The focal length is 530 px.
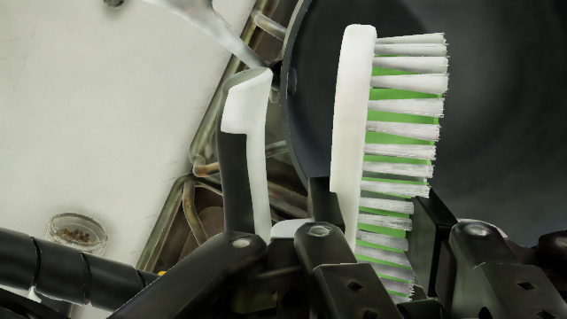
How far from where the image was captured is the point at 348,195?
151mm

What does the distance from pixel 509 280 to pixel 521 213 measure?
194 mm

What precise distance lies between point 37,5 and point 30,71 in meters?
0.04

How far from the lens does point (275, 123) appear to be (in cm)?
37.3

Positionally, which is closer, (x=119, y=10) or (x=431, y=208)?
(x=431, y=208)

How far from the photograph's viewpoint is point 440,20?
29.2 cm

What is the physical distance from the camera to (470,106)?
307mm

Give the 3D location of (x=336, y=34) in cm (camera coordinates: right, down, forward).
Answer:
(2.9, -7.0, 29.4)

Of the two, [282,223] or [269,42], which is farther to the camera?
[269,42]

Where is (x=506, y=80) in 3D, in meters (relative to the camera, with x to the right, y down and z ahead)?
(0.128, -0.046, 0.302)

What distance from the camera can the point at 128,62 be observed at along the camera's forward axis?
33.5 centimetres

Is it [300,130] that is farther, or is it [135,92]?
[135,92]

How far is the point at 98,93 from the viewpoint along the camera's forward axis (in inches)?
13.41

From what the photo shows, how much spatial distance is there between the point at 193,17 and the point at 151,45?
137 millimetres

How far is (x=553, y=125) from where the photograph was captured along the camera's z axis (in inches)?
11.78

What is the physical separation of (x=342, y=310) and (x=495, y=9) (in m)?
0.25

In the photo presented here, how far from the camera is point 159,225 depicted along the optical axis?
0.36m
